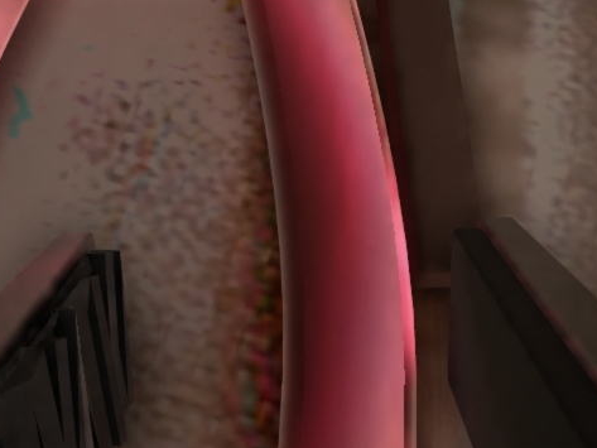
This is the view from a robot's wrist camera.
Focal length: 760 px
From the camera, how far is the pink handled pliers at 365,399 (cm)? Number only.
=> 8.2
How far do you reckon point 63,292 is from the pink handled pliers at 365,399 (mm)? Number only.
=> 34
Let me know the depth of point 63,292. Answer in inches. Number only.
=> 2.7
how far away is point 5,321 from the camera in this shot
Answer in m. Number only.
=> 0.062
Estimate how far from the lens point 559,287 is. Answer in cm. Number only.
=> 6.5
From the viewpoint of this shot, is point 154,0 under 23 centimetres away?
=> Yes.
